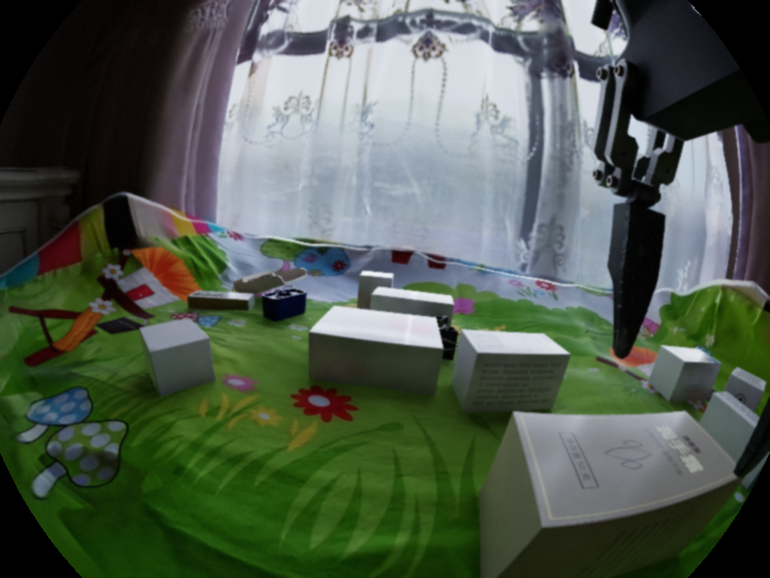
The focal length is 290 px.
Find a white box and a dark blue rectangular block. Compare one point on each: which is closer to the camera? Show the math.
White box: pixel (337, 356), depth ≈ 17.6 cm
Dark blue rectangular block: pixel (281, 304), depth ≈ 27.6 cm
Compare the depths: 17.6 < 27.6
Closer to the camera: white box
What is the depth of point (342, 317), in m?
0.208
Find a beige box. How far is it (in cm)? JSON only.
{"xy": [579, 503], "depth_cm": 4.5}
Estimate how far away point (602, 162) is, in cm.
9.3
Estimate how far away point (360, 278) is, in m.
0.335
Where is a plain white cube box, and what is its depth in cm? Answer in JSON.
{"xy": [171, 352], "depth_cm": 13.2}
